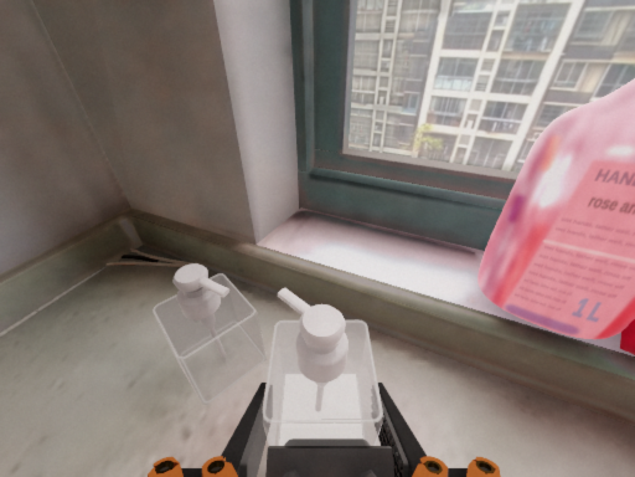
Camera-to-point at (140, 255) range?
The point at (140, 255) sits about 38.7 cm away.
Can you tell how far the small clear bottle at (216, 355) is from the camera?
The camera is 21.0 cm from the small clear bottle at (216, 355).
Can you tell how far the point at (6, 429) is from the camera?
21.9 cm, roughly.
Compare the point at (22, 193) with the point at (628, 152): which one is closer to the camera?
The point at (628, 152) sits closer.
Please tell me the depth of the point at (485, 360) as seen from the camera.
It's 24.6 cm away.
